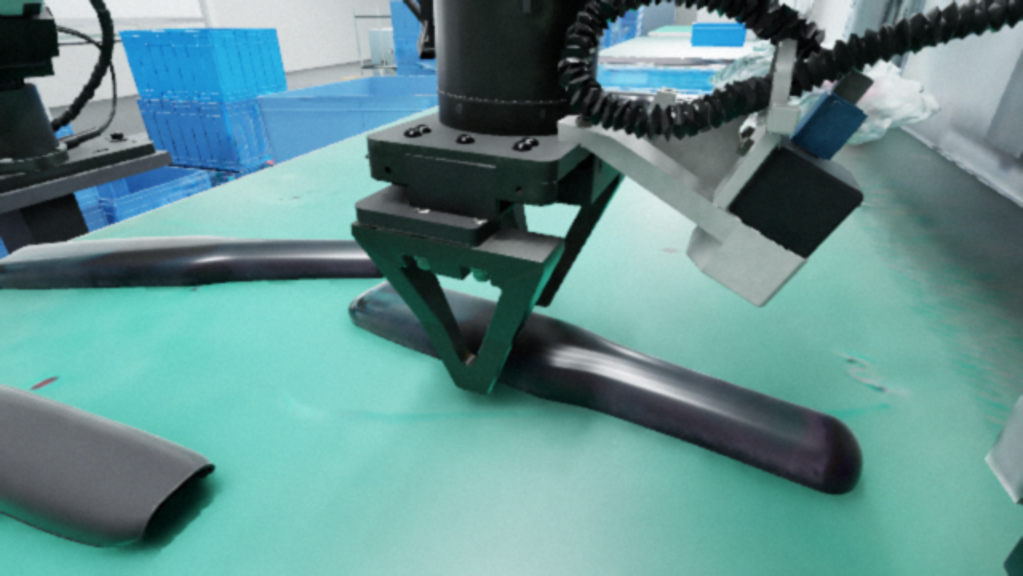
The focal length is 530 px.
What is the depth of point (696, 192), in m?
0.16
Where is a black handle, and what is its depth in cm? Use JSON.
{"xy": [109, 503], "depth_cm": 15.7}
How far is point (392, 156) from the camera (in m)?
0.16
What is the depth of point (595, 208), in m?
0.24
